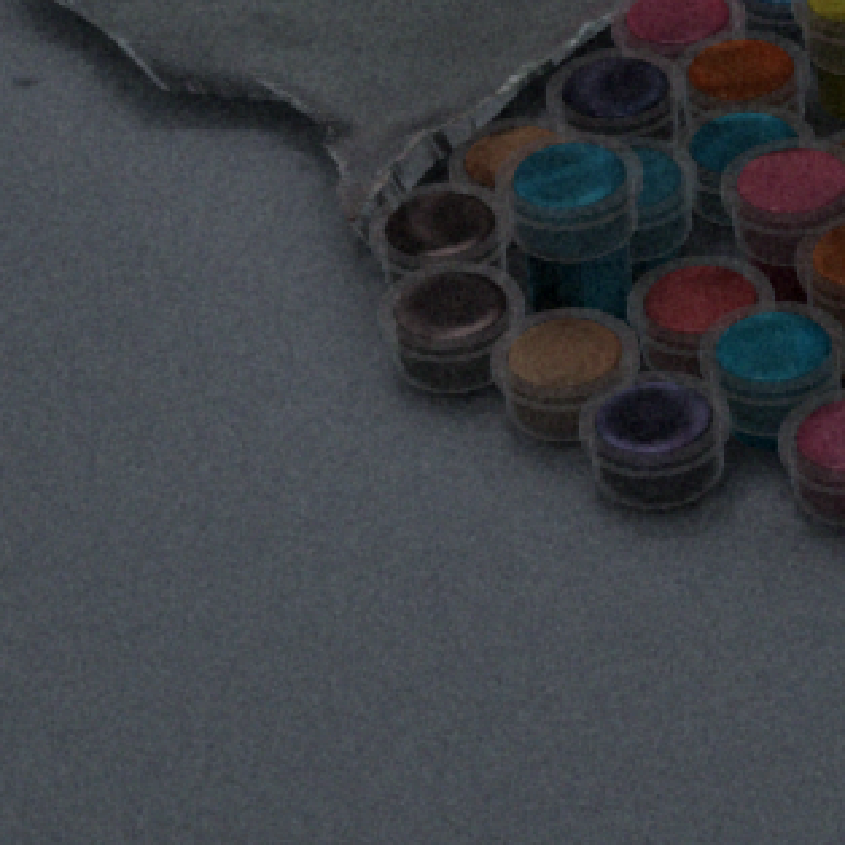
Width-wise, the paint pot near (668, 442) comes in at 2.4 cm.
